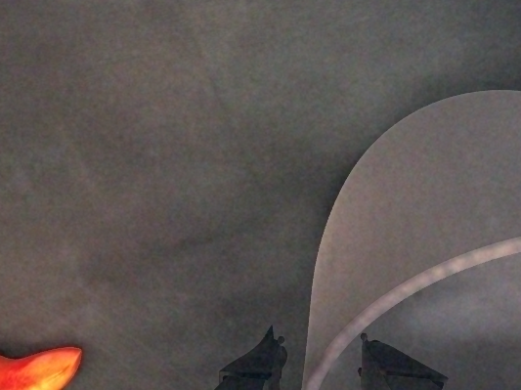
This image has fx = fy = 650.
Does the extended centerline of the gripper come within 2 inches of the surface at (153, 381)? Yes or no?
No.

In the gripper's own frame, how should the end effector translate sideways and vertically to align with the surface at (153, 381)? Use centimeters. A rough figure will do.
Left 8 centimeters; down 7 centimeters.

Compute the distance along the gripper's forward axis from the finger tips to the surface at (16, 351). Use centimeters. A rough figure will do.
11 centimeters.

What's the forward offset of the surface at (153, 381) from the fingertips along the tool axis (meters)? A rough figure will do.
0.12 meters.

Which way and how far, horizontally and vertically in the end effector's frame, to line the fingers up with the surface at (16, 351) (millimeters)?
Left 140 millimeters; down 54 millimeters.

